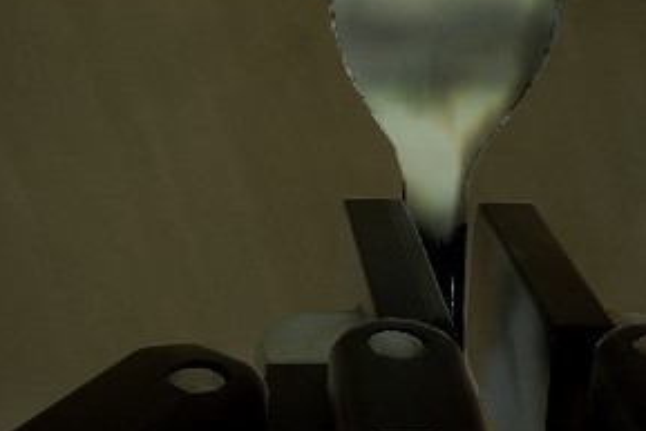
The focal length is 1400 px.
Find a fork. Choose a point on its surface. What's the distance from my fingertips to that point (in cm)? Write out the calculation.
Where the fingertips would meet: at (434, 272), depth ≈ 17.1 cm
Fork: at (466, 14), depth ≈ 16.7 cm
Ahead = object depth - fingertip depth = 16.7 - 17.1 = -0.4 cm
Right of the fingertips ≈ 0.3 cm
Down from the fingertips ≈ -3.1 cm
Total distance = sqrt(ahead^2 + right^2 + down^2) = sqrt((-0.4)^2 + 0.3^2 + (-3.1)^2) = 3.1 cm
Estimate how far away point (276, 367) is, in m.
0.132
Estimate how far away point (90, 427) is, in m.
0.111
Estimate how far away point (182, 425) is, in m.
0.112
